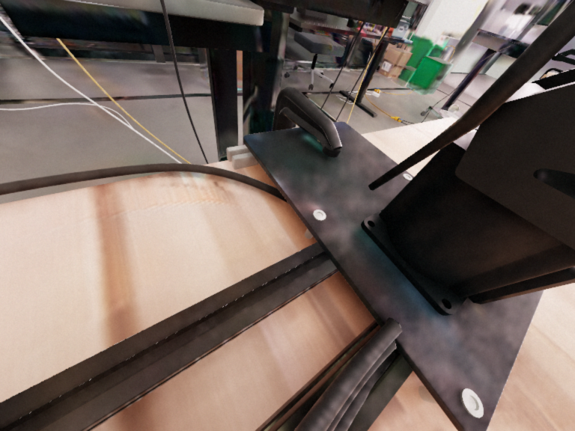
Q: What's the depth to the point at (180,408) in centimetres?
A: About 7.7 centimeters.
Q: Which one is less deep in the scene, the point at (573,325) or the point at (406,362)?
A: The point at (406,362).
Q: Let me know the depth of the point at (114,275). Measure in centimetres.
A: About 10.1 centimeters.
